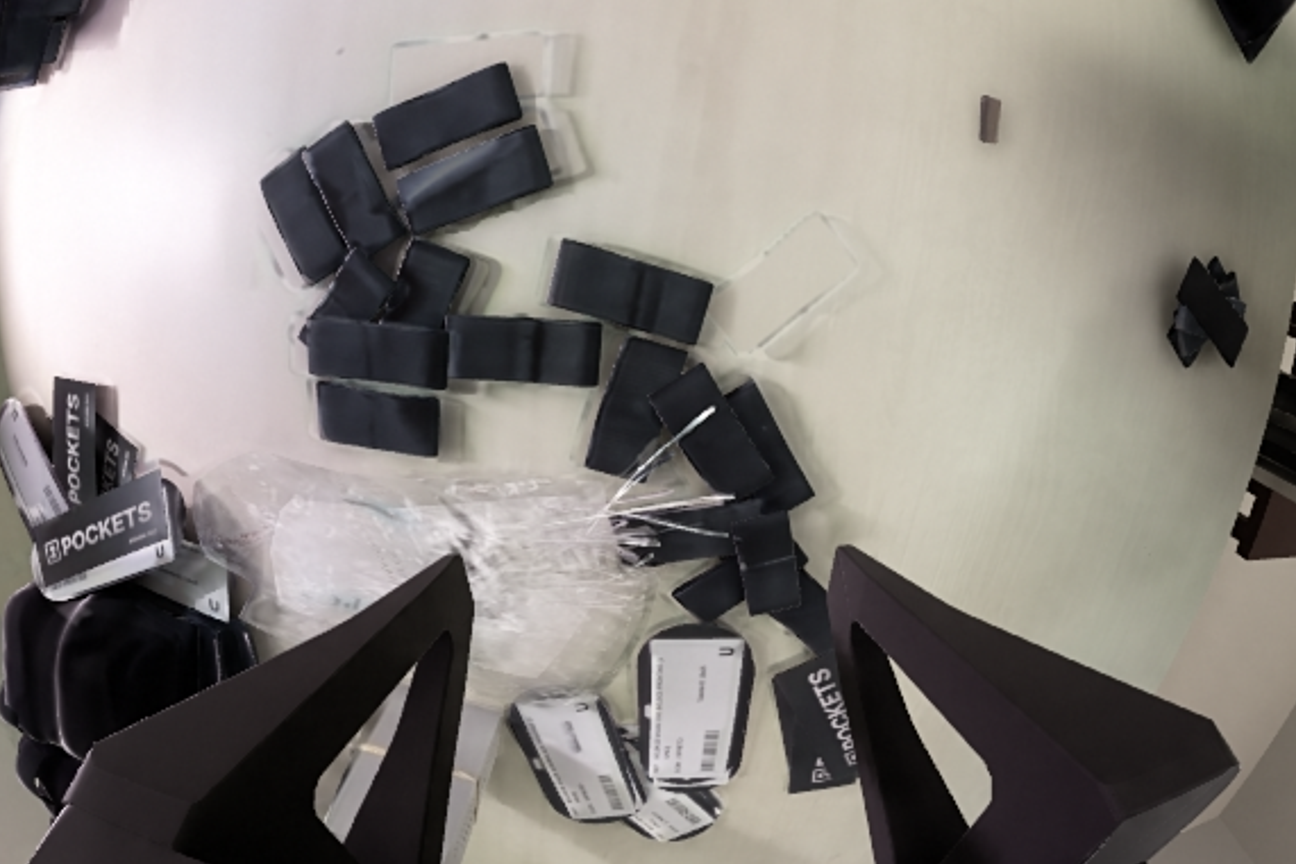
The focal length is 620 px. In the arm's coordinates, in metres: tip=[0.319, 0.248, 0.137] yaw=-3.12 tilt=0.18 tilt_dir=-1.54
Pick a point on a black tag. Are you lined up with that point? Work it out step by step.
Black tag: pixel (76, 395)
Going straight down, the gripper lands at: (648, 398)
Error right in the picture ≈ -0.303 m
Error up in the picture ≈ 0.013 m
Picture right, in the arm's axes = (cos(yaw), sin(yaw)) = (cos(-3.12), sin(-3.12)) = (-1.000, -0.022)
Picture up, in the arm's axes = (-sin(yaw), cos(yaw)) = (0.022, -1.000)
Move = error right * picture right + error up * picture up = -0.303 * (-1.000, -0.022) + 0.013 * (0.022, -1.000) = (0.303, -0.006) m
New position = tip + move = (0.319, 0.248) + (0.303, -0.006) = (0.622, 0.242) m
Distance to move = sqrt(0.303^2 + (-0.006)^2) = 0.303 m
Lined up (within 0.02 m)? 0.303 >= 0.02, so no
